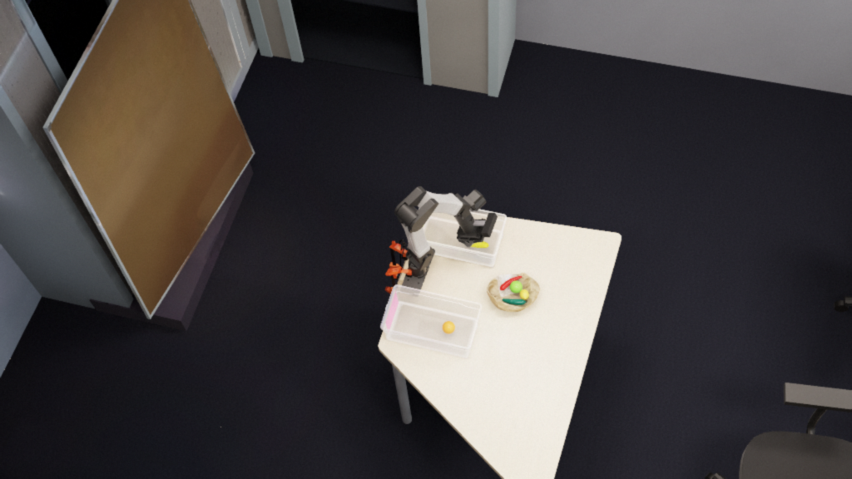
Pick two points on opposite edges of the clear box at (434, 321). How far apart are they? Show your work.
Actual size ≈ 32.8 cm
Edges: (385, 310), (475, 331)
Size in the image = sqrt((475 - 385)^2 + (331 - 310)^2) = 92 px
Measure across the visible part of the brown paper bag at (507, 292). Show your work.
Actual size ≈ 18.9 cm
Edges: (487, 294), (539, 290)
Size in the image = sqrt((539 - 487)^2 + (294 - 290)^2) = 52 px
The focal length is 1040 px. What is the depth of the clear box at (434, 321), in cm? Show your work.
Distance = focal length * actual size / size in the image = 1040 * 32.8 / 92 = 370.8 cm
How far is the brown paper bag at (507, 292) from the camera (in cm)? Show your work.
Distance = focal length * actual size / size in the image = 1040 * 18.9 / 52 = 378.0 cm
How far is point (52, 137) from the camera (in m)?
3.306
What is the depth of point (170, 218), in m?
4.321
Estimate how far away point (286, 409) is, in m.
4.312
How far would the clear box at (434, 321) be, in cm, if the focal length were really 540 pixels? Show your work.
Distance = focal length * actual size / size in the image = 540 * 32.8 / 92 = 192.5 cm
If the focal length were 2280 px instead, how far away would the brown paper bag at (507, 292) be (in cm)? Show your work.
Distance = focal length * actual size / size in the image = 2280 * 18.9 / 52 = 828.7 cm
